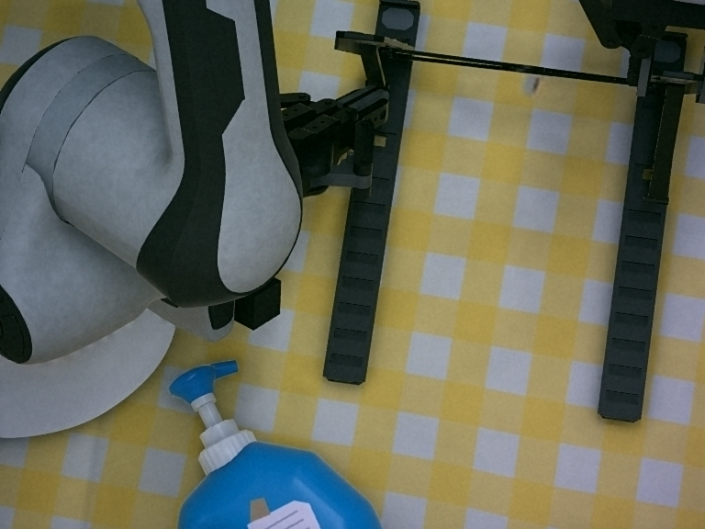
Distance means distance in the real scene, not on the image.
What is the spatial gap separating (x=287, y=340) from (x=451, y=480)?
0.146 metres

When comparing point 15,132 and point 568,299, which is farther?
point 568,299

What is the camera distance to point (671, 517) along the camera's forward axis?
129.3 cm

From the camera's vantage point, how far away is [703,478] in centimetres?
129.8

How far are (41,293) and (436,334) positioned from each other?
348mm

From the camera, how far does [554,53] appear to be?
136.3cm

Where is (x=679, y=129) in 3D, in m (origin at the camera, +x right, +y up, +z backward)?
(0.224, 0.093, -1.346)

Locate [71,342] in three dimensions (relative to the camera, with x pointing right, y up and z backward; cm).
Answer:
(-15.6, -4.3, -109.3)

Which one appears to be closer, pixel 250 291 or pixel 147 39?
pixel 250 291

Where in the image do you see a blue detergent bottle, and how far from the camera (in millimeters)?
[189, 386], 1287 millimeters

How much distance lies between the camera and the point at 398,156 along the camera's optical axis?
1.353 metres

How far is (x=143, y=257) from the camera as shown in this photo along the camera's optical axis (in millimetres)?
1018

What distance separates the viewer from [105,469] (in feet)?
4.356

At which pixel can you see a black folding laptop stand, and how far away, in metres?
(342, 366), 1.321 metres

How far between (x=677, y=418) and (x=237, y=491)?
297 millimetres

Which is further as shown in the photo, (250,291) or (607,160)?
(607,160)

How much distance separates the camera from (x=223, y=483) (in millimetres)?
1258

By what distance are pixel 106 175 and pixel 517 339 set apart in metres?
0.399

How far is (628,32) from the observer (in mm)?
1126
